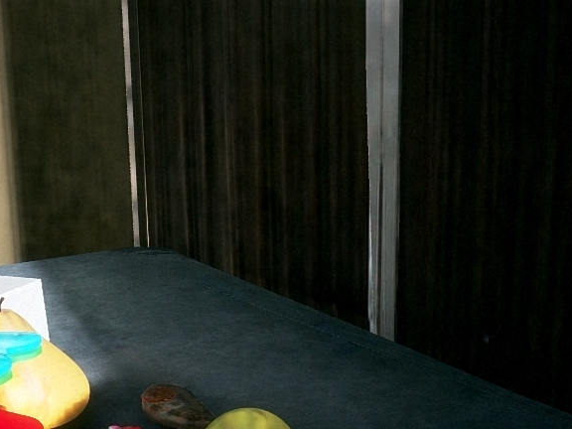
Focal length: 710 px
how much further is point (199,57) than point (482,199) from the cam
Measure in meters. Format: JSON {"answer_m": 0.318}
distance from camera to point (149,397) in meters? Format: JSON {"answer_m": 0.563}
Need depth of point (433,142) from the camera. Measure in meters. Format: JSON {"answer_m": 0.816}
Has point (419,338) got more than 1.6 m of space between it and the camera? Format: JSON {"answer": false}
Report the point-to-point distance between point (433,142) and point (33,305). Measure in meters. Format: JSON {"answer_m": 0.470}
